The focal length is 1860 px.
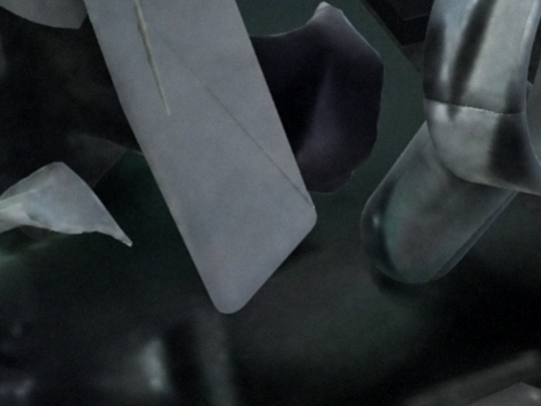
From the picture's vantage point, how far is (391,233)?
52.5cm

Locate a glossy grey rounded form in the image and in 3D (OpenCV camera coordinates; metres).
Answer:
(484, 119), at (0.049, -0.019, 0.423)

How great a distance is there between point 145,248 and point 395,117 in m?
0.103

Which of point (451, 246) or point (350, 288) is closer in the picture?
point (451, 246)

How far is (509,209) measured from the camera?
57.9 centimetres

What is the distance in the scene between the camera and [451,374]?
52.1 cm

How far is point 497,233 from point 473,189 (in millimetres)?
86

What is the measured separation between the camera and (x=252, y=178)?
0.402 m

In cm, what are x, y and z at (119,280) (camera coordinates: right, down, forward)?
(-4.5, 2.3, 55.8)

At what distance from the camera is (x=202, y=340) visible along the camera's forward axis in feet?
1.758

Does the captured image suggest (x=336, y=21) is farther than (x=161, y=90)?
Yes

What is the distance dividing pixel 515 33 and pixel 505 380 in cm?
13.7

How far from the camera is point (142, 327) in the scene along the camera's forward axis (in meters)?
0.541

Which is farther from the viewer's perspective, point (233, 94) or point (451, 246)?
point (451, 246)

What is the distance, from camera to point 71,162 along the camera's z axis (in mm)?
435

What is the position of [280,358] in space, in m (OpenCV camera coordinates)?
(0.003, 0.044, 0.529)

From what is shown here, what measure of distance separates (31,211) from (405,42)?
1.668 m

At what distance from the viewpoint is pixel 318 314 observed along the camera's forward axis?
54.3 cm
